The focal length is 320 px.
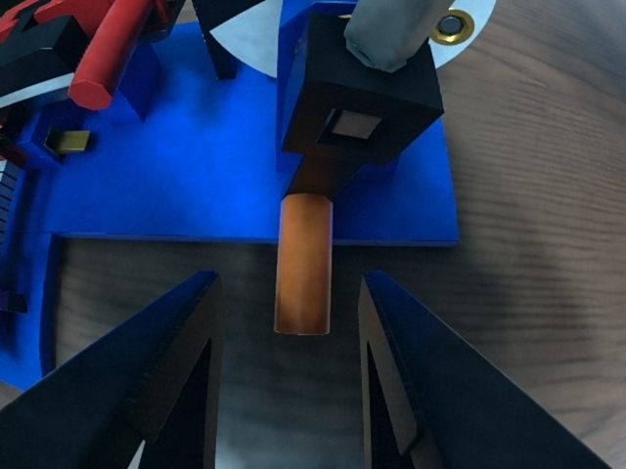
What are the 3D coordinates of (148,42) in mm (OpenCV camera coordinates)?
(-54, -63, 84)

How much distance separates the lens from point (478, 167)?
12.9 cm

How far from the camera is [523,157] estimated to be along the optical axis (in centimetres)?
13.1

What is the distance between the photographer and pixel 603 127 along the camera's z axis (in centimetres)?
14.0

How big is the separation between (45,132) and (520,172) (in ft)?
0.708

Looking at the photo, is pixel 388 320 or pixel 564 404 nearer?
pixel 388 320

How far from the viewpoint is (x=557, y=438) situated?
0.025 metres

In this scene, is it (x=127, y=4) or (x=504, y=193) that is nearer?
(x=127, y=4)

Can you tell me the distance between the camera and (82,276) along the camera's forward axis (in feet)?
0.377

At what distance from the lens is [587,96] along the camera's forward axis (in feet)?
0.480

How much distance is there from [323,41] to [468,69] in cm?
14.1

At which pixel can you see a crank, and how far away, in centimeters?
(327, 84), 4.4 centimeters

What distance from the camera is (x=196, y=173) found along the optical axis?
0.116m

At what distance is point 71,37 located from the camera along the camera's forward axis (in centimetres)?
6.4

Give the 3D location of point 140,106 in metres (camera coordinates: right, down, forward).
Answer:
(-0.073, -0.054, 0.117)

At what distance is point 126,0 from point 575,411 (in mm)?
228

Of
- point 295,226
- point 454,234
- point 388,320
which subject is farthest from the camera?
point 454,234

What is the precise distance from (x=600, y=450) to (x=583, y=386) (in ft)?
0.146
